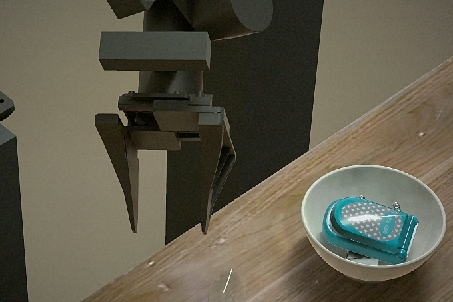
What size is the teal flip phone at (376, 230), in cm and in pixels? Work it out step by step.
Actual size ≈ 8.9 cm
Edges: (324, 214), (412, 242)
Size in pixels = √((412 − 324)² + (242 − 214)²) = 92 px
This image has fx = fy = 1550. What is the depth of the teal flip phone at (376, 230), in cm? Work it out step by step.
Depth = focal length × actual size / size in pixels = 1550 × 8.9 / 92 = 149.9 cm
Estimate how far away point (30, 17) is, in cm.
322.3
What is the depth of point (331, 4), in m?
3.28
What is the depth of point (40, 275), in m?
2.69
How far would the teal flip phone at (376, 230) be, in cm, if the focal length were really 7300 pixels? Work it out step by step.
Depth = focal length × actual size / size in pixels = 7300 × 8.9 / 92 = 706.2 cm
